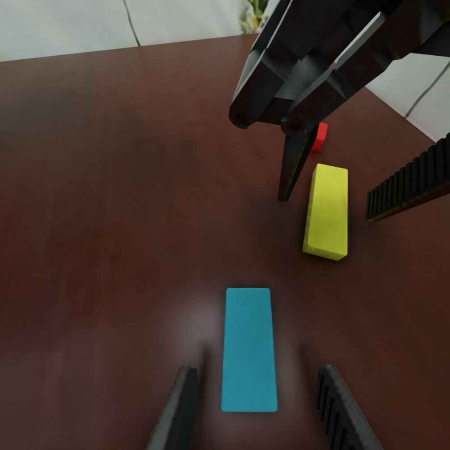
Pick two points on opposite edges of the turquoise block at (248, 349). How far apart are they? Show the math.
Real size: about 2.8 cm
Edge pixels: (223, 349), (274, 349)
Size in pixels = 274 - 223 = 51 px
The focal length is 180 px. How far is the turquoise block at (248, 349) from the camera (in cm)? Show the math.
Distance from the camera = focal length * real size / size in pixels = 180 * 2.8 / 51 = 9.9 cm
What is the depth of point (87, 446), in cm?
9.1
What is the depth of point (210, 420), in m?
0.096
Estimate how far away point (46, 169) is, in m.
0.181
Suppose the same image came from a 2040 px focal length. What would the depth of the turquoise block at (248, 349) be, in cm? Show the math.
Distance from the camera = focal length * real size / size in pixels = 2040 * 2.8 / 51 = 112.0 cm
